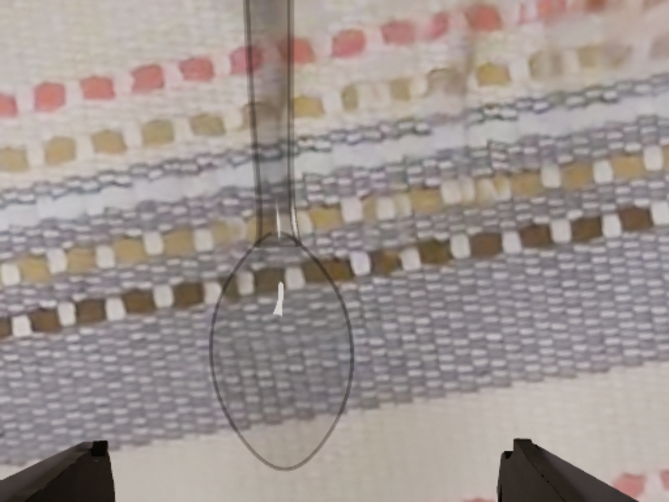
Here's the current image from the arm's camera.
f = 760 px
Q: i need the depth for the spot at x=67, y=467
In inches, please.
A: 4.1 in from the camera.
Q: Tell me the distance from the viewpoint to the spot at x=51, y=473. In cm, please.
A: 10.1 cm from the camera.
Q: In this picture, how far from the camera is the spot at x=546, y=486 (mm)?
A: Its depth is about 99 mm.
